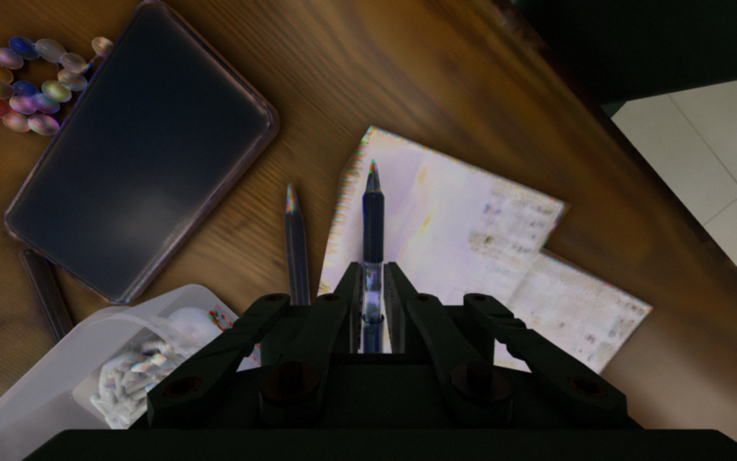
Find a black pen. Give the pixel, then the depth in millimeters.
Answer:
(58, 312), 186 millimeters

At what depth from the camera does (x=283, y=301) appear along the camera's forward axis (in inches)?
3.70

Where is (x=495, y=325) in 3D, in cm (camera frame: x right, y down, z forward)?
(3.5, 2.6, 7.7)

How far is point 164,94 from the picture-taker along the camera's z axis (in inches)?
5.72

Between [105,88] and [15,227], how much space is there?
10.6 centimetres

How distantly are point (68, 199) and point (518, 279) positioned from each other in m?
0.28

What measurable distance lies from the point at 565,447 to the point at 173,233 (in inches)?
7.70

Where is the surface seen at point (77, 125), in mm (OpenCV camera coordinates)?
(-157, -57, 150)

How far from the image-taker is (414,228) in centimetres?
17.5

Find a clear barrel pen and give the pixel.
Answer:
(371,243)

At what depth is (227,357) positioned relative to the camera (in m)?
0.06

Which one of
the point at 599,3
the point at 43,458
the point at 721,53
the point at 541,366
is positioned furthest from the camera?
the point at 599,3

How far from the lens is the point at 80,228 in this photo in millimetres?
166

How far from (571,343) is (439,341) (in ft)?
0.63

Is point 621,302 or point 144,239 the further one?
point 621,302

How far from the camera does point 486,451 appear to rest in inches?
1.35

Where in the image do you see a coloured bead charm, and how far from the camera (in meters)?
(78, 82), 0.147 meters

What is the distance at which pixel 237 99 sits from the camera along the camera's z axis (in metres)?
0.15

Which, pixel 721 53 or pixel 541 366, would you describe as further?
pixel 721 53

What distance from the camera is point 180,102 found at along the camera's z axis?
14.6cm

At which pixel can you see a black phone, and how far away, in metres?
(126, 216), 0.164 metres
